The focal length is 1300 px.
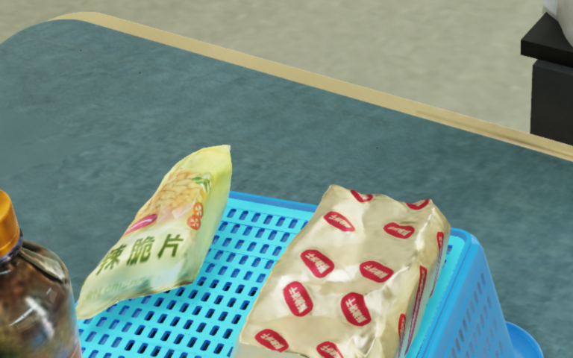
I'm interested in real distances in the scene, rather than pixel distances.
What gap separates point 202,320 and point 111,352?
50mm

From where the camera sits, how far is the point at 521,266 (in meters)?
0.848

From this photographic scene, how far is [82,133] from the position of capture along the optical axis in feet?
3.319

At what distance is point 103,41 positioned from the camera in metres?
1.120

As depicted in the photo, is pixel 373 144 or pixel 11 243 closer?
pixel 11 243

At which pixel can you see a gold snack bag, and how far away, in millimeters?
(365, 257), 657 millimeters

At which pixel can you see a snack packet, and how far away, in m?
[195, 203], 0.668 m

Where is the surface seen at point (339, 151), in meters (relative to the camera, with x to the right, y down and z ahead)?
(0.039, -0.021, 0.965)

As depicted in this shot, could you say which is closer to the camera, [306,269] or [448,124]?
[306,269]

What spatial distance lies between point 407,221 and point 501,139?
0.310m

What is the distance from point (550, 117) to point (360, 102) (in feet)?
0.534

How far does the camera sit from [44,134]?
39.94 inches

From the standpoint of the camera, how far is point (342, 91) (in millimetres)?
1039

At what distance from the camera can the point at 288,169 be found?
3.124 feet

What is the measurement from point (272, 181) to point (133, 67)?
20.6 centimetres

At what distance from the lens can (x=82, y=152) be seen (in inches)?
39.01

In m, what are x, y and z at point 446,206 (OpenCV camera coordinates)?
(0.111, 0.019, 0.903)

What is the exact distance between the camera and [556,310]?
2.667 feet

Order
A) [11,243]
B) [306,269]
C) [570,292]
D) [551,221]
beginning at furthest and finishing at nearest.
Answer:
[551,221]
[570,292]
[306,269]
[11,243]
